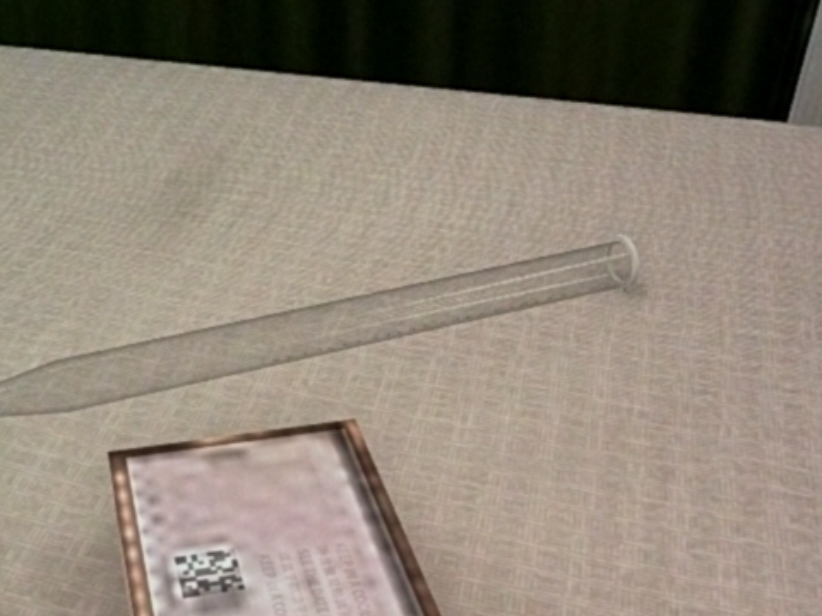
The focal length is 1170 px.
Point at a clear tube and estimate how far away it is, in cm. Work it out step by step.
Position in the image: (459, 298)
Endpoints: (269, 315), (280, 364)
Apparent span = √((280 - 269)² + (364 - 315)²) = 50 px
True span ≈ 1.4 cm
Depth = focal length · true span / apparent span = 1170 · 1.4 / 50 = 32.8 cm
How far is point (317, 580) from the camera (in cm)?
23.2
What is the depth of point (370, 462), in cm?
26.1
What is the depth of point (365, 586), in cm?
23.1
